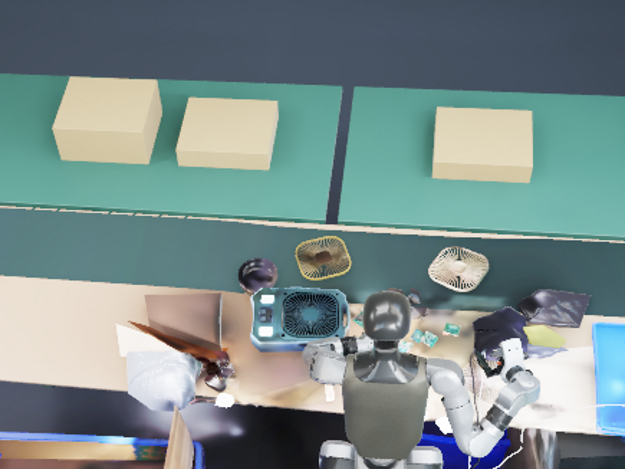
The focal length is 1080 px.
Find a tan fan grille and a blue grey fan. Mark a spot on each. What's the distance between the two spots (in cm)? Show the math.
Tan fan grille: pixel (459, 269), depth ~ 316.2 cm
Blue grey fan: pixel (318, 312), depth ~ 305.9 cm
Offset across the image ~ 44.2 cm
Depth offset = 316.2 - 305.9 = 10.3 cm
Straight-line distance = sqrt(offset across the image**2 + depth offset**2) = sqrt(44.2**2 + 10.3**2) = 45.4 cm
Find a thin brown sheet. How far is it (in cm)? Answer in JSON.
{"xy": [177, 345], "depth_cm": 309.4}
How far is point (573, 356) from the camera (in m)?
2.961
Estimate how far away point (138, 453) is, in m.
3.140
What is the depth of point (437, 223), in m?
3.291
